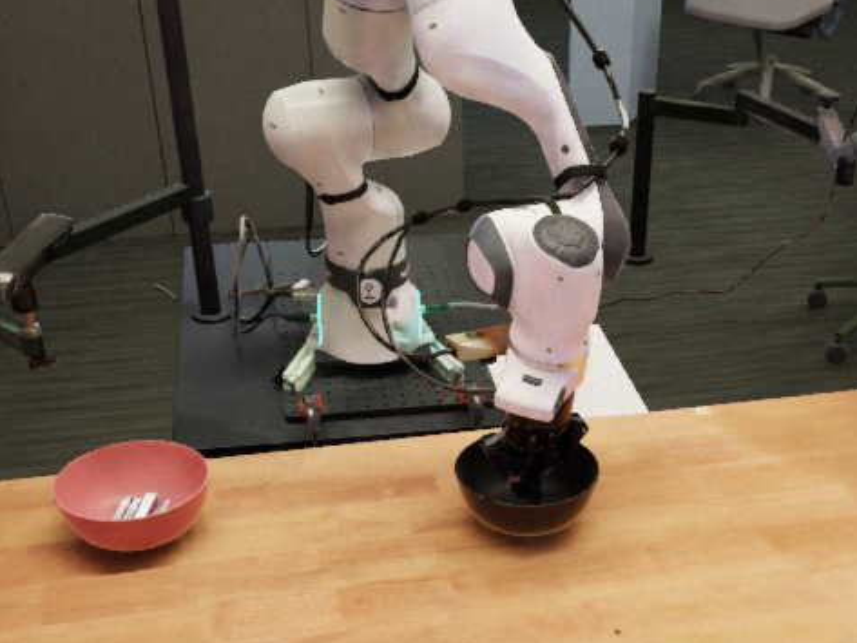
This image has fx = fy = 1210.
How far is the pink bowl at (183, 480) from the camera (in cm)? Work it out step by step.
Real size ≈ 16.9 cm
Edges: (52, 495), (206, 495)
Apparent size = 206 − 52 = 154 px
Depth = focal length × real size / apparent size = 1210 × 16.9 / 154 = 132.8 cm
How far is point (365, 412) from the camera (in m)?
1.693
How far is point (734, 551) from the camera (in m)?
1.412
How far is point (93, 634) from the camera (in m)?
1.246
